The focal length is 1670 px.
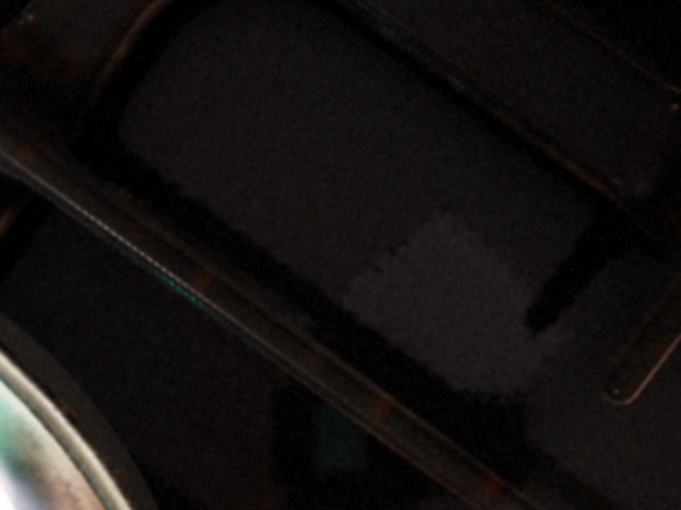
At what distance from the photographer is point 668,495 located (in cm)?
28.9

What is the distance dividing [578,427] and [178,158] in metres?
0.08

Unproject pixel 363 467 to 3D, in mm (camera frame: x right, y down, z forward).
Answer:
(4, 37, 289)

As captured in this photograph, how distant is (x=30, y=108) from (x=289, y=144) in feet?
0.18

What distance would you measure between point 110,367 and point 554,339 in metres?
0.08

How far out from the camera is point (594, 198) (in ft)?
0.94

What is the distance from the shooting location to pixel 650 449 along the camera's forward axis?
28.8 cm

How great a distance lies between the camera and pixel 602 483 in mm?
289

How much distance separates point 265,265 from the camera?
287 millimetres

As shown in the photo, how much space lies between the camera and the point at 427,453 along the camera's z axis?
0.23 m

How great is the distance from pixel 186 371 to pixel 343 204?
39mm

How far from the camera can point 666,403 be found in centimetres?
28.8

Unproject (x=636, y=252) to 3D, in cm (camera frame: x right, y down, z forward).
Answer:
(5.0, 0.0, 28.7)

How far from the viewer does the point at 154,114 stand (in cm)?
28.6

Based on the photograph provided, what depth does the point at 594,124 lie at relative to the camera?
0.26m

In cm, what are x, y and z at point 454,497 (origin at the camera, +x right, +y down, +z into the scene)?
(2.0, 4.2, 28.9)
